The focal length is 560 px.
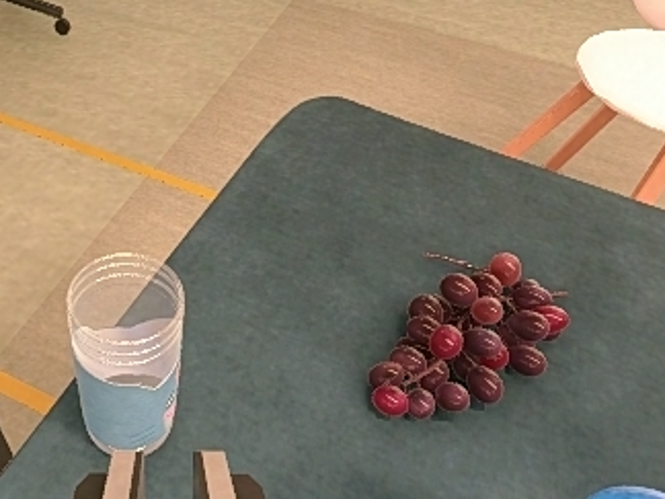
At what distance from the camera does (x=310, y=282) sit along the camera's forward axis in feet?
1.38

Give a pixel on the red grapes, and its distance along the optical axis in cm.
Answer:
(452, 337), 36.9 cm

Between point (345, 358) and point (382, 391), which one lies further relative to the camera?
point (345, 358)

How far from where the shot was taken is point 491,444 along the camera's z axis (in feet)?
1.21

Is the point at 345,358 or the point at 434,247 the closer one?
the point at 345,358

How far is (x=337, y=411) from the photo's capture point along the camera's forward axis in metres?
0.35

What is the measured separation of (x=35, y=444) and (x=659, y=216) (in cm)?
52.6

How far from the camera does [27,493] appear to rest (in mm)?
260

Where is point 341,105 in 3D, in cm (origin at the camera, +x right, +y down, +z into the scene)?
(-0.1, -13.6, 58.7)

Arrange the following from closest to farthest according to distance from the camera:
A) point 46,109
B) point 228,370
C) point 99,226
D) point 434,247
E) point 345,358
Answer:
point 228,370
point 345,358
point 434,247
point 99,226
point 46,109

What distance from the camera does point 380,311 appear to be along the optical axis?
1.374 ft

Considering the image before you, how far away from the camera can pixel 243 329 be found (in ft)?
1.23

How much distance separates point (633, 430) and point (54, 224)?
4.324 ft

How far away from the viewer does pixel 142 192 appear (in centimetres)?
151.3

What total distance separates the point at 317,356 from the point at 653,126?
46.39 inches

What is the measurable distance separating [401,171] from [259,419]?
0.916 feet

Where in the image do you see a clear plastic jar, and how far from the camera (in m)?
(128, 313), 0.280 m

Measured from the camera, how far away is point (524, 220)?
525 mm

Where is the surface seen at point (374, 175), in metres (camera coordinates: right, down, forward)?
(0.027, -0.061, 0.523)
